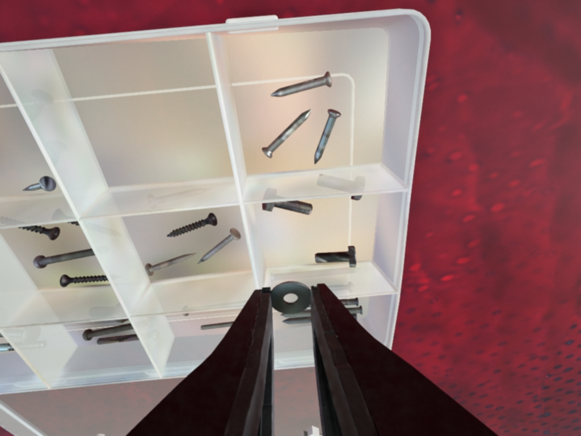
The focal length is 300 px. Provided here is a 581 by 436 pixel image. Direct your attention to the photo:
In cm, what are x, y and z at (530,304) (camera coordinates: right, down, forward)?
(14.4, 5.1, 18.0)

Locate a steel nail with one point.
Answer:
[325,132]

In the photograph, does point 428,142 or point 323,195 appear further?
point 428,142

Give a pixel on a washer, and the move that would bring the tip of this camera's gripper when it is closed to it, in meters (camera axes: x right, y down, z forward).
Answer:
(301, 305), offset (0.003, 0.001, 0.000)

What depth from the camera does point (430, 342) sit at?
0.194 m

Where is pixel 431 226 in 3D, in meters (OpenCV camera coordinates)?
(0.070, 0.004, 0.149)

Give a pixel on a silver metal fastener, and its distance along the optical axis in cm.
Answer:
(277, 93), 11.0 cm

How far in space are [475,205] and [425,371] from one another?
5.16 inches

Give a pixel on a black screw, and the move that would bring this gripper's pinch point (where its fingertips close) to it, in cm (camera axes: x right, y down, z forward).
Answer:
[55, 231], offset (-10.6, -2.2, 3.6)

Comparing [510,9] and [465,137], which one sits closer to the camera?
[510,9]

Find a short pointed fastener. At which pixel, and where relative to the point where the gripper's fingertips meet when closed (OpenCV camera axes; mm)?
[49,184], offset (-99, -41, 23)

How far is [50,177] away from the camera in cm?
12.4

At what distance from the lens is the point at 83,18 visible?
0.100 metres

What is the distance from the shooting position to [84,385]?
0.156m

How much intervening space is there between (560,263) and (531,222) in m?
0.039

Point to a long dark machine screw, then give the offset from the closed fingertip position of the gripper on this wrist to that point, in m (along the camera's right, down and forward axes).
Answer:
[42, 260], offset (-0.116, -0.008, 0.041)

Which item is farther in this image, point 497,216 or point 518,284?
point 518,284

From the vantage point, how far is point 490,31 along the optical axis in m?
0.107

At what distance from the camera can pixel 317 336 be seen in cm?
7.9

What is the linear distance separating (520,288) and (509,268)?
0.066ft

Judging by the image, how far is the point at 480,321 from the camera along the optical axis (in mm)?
186

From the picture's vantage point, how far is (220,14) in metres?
0.101

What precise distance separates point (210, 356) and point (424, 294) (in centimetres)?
14.6
